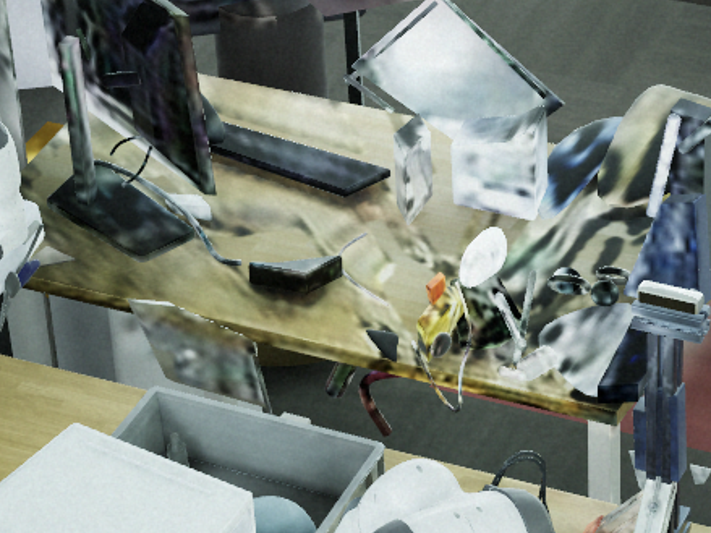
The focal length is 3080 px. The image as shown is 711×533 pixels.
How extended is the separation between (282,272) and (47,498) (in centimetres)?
97.5

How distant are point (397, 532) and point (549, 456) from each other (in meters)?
2.506

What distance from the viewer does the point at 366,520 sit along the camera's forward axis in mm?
3538

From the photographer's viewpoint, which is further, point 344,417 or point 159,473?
point 344,417

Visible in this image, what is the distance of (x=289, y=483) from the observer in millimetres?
4621

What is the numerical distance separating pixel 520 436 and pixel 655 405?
1.658m

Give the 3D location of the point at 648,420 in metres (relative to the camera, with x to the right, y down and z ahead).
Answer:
(0.410, 0.215, 4.298)

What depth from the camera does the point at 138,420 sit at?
4.586 metres

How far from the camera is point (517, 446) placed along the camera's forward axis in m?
5.904

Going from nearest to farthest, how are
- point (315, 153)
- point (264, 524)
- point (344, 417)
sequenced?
point (264, 524) → point (315, 153) → point (344, 417)

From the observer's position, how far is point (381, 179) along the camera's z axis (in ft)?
17.391

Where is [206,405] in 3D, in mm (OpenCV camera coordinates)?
(-223, 208, 4598)

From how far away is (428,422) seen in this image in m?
5.982

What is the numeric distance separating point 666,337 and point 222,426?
757 millimetres

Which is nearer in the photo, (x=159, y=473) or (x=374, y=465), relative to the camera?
(x=159, y=473)

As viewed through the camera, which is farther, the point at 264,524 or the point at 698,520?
the point at 698,520

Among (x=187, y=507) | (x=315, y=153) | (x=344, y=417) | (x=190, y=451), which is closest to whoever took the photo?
(x=187, y=507)

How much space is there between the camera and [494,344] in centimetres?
488.4

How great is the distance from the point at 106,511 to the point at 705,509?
1.883 metres

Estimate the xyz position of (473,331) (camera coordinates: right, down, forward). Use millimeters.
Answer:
(189, 104, 4916)

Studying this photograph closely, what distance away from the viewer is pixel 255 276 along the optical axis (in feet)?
16.564

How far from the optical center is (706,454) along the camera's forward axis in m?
5.851

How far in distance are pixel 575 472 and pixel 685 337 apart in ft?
5.461
